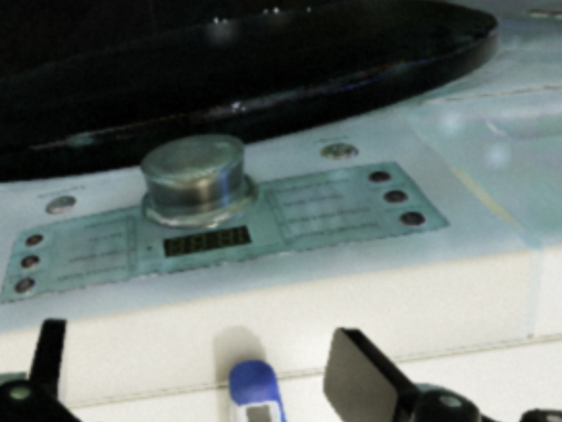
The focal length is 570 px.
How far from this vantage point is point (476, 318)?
25.9cm

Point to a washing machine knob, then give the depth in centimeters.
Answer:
(216, 174), 27.1 centimeters

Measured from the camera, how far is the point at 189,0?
3.764ft

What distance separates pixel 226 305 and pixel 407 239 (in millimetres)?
80

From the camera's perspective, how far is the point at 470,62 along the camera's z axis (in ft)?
1.49

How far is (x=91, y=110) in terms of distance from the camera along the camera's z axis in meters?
0.36

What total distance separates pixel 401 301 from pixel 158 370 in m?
0.10

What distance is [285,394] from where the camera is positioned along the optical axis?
0.26 metres

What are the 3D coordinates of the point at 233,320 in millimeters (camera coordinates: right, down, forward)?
(-20, 46, 238)

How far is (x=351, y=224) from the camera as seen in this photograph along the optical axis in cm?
27.3

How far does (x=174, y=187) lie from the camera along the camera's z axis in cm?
27.0

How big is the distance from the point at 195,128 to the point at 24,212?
0.369 ft

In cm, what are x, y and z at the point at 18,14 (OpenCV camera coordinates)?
(-50.6, -38.0, 107.9)

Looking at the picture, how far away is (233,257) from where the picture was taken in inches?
10.05
